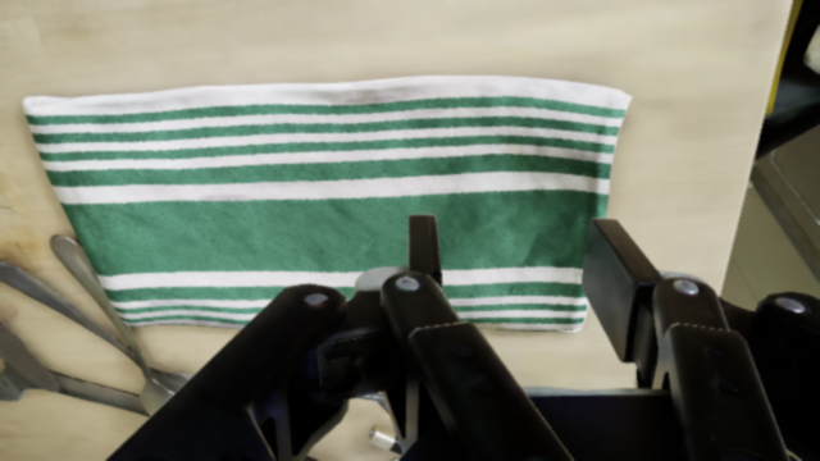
Query: How far must the end effector move forward until its tips are level with the spoon at (40, 291)?
Result: 21.7 cm
Query: Going 44 cm along the direction the fingers point: short of the spot at pixel (130, 124) still?
Result: No
Query: How should I move — left/right, up/down — so the gripper aims at the spoon at (40, 291)?
Result: 27.6 cm left / 13.6 cm down
Query: Is the gripper going to be short of the spot at pixel (415, 156) even after moving 8 cm in the direction it points?
Result: Yes
